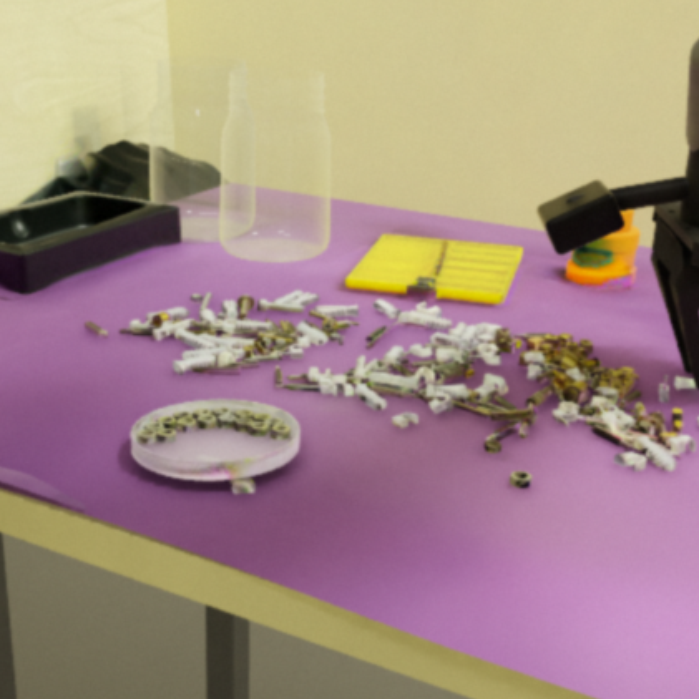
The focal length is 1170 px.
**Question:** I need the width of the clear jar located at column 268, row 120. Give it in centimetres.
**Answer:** about 8.9 centimeters

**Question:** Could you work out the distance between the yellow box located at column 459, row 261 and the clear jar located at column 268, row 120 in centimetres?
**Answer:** about 18.9 centimeters

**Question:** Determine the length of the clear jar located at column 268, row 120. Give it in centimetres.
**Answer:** about 16.6 centimeters

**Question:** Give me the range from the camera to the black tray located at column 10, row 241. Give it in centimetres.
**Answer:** about 98.4 centimeters

